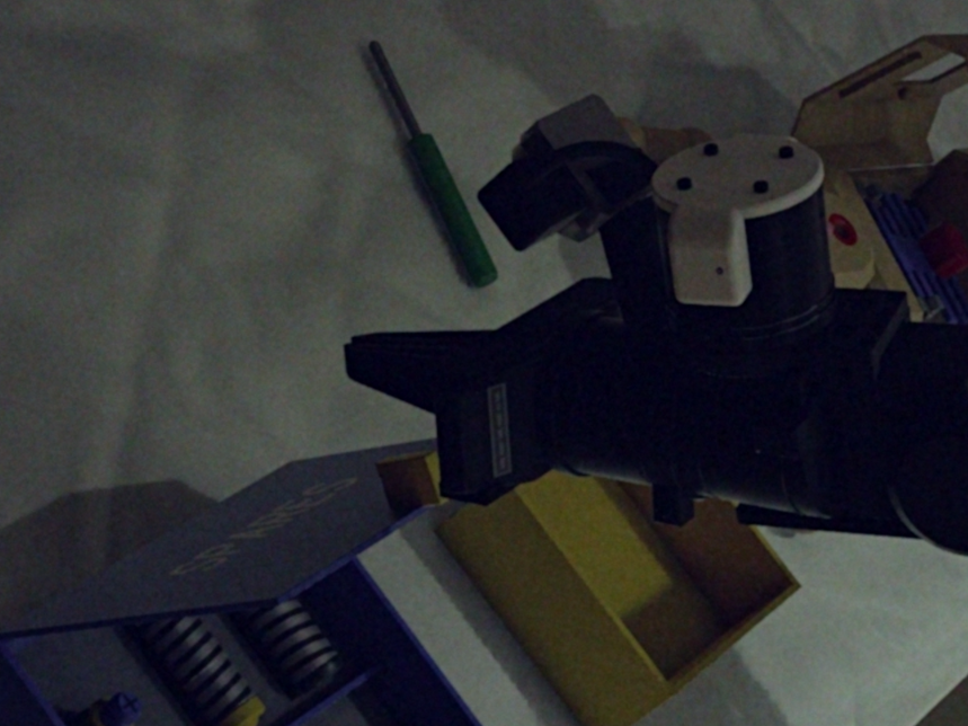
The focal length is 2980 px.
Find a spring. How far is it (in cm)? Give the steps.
Pixel: (187, 661)
Opposite edges: (181, 686), (226, 653)
Span in the image = √((226 - 181)² + (686 - 653)²) = 56 px
Actual span ≈ 2.3 cm
Distance = focal length · actual span / span in the image = 2980 · 2.3 / 56 = 122.4 cm
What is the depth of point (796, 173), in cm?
98.5
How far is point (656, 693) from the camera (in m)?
1.361
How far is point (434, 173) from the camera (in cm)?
151.2
